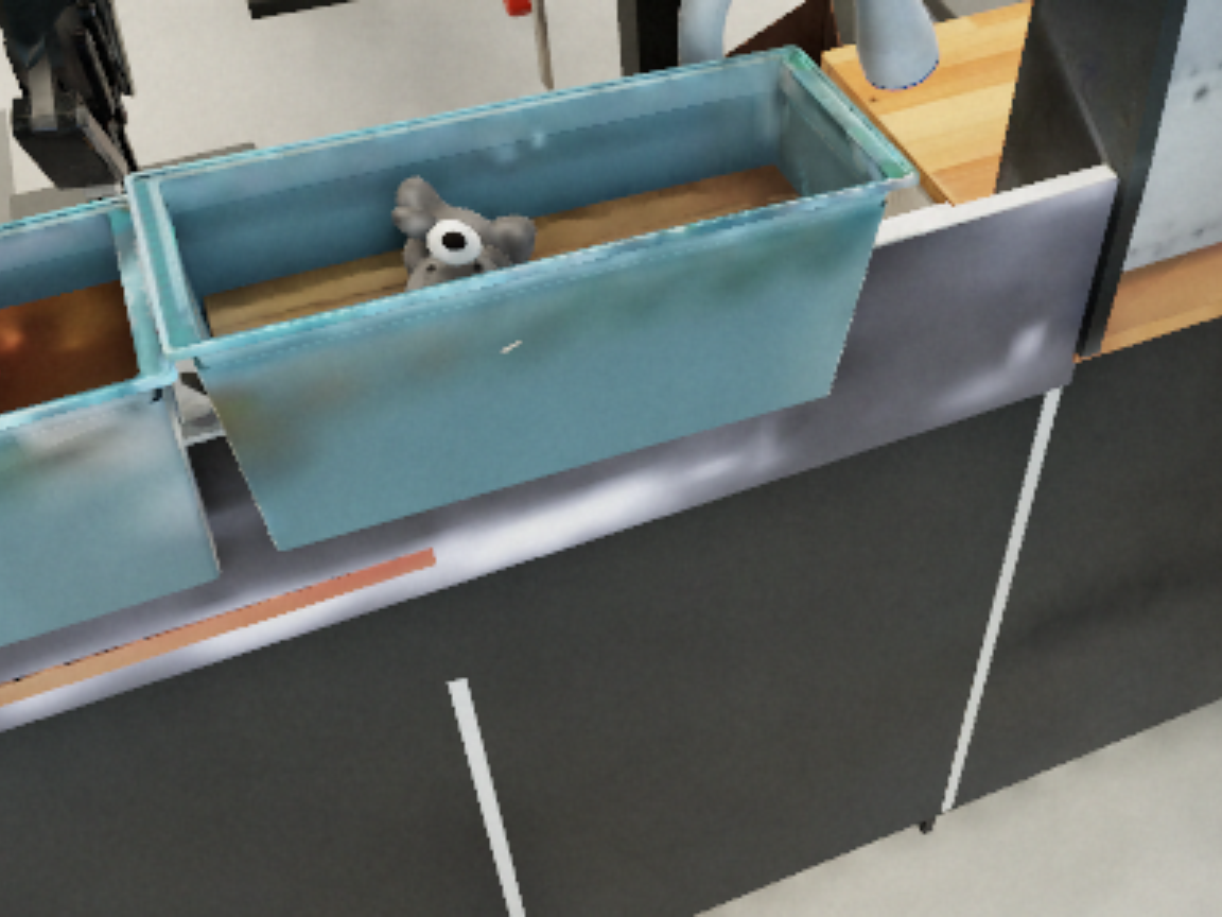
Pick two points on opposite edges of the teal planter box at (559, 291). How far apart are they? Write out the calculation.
Physical size ≈ 24.6 cm
Edges: (194, 364), (878, 228)
Size in pixels = √((878 − 194)² + (364 − 228)²) = 697 px
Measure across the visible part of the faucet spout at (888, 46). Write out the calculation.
Physical size ≈ 3.6 cm
Edges: (856, 46), (938, 46)
Size in pixels = 938 − 856 = 82 px
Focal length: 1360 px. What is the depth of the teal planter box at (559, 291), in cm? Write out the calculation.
Depth = focal length × physical size / size in pixels = 1360 × 24.6 / 697 = 48.0 cm
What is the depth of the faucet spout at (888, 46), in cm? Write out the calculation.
Depth = focal length × physical size / size in pixels = 1360 × 3.6 / 82 = 59.7 cm
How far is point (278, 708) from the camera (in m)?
0.646
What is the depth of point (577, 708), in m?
0.751
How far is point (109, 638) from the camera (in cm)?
55.4
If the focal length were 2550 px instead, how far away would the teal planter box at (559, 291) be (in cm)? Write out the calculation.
Depth = focal length × physical size / size in pixels = 2550 × 24.6 / 697 = 90.0 cm
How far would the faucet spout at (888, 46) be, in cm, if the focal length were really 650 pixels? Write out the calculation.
Depth = focal length × physical size / size in pixels = 650 × 3.6 / 82 = 28.5 cm
